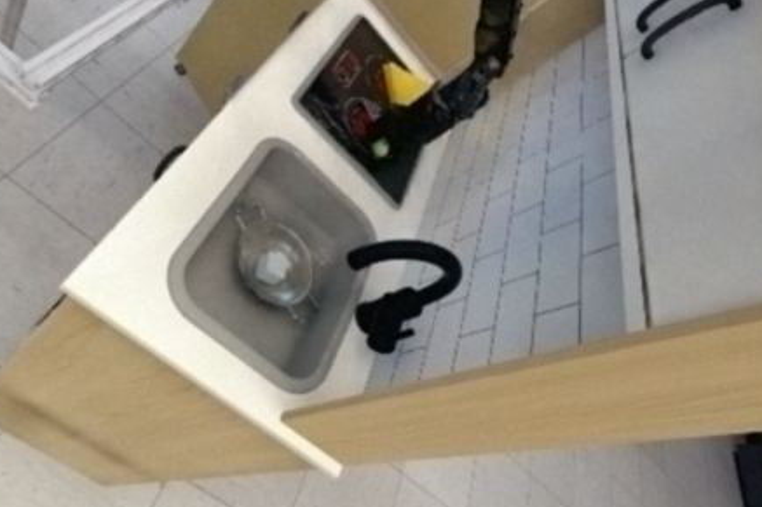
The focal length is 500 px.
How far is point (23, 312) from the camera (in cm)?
93.2
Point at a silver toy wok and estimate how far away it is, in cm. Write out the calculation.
Pixel: (299, 251)
Endpoints: (239, 264), (311, 258)
Size in pixels = √((311 - 239)² + (264 - 258)²) = 72 px
True size ≈ 8.4 cm
Distance from the camera = focal length · true size / size in pixels = 500 · 8.4 / 72 = 58.3 cm
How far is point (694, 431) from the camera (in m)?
0.26
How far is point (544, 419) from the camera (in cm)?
29.3
